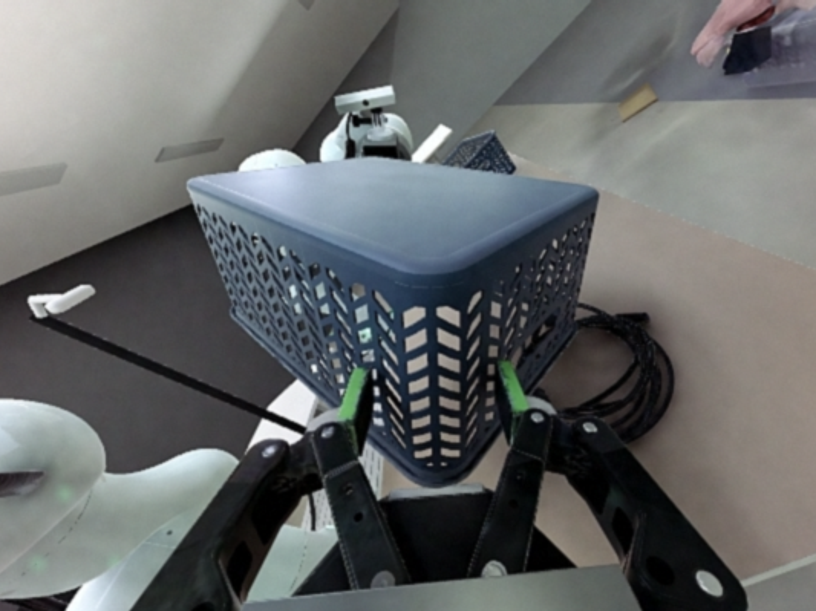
* **fingertips → the black coiled cable near [626, 432] (centimetres):** 23.0
* **sideways alignment to the black power cable near [614, 406] (centimetres):** 16.2 right
* **the black power cable near [614, 406] forward separation from the fingertips along the tool axis (centimetres):** 6.3
* **EE vertical move in image to aim at the black power cable near [614, 406]:** down
